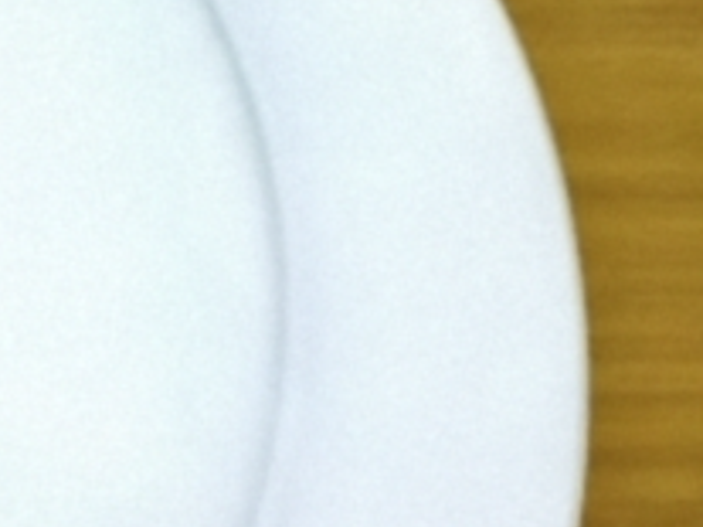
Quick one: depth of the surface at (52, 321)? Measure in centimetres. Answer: roughly 24.5 centimeters
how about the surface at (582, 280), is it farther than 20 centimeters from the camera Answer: yep
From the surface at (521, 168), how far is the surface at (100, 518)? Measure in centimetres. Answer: roughly 5.1 centimeters
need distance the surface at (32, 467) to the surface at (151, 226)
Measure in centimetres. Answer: roughly 2.3 centimeters
